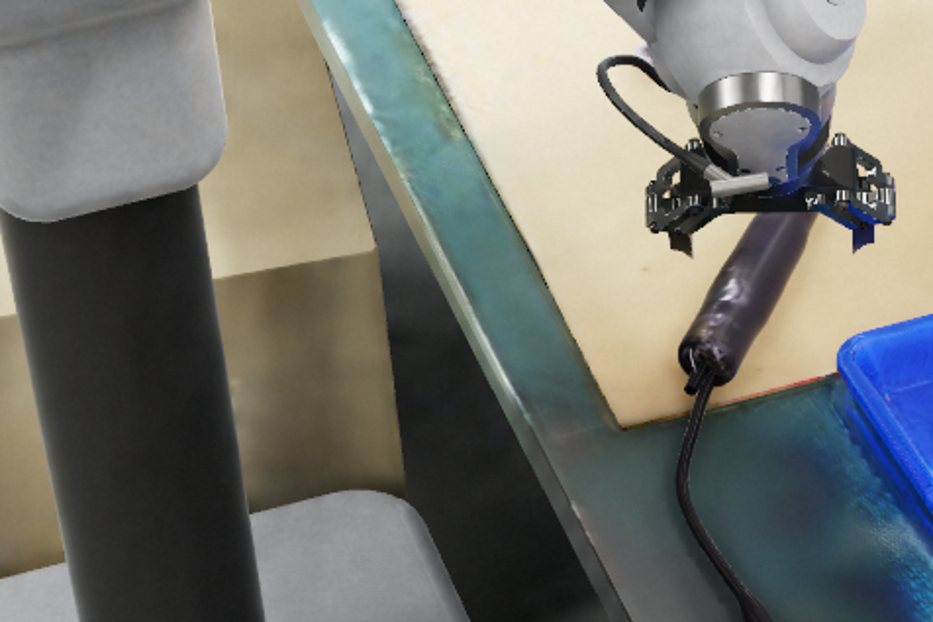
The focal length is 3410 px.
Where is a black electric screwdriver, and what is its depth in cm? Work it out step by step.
Position in the image: (783, 244)
Edge pixels: (717, 274), (775, 306)
Apparent size = sqrt((775 - 717)^2 + (306 - 274)^2) = 66 px
True size: about 3.9 cm
Distance = focal length * true size / apparent size = 3410 * 3.9 / 66 = 201.5 cm
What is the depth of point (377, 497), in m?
2.668
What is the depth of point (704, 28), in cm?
158.9
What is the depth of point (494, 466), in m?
3.081
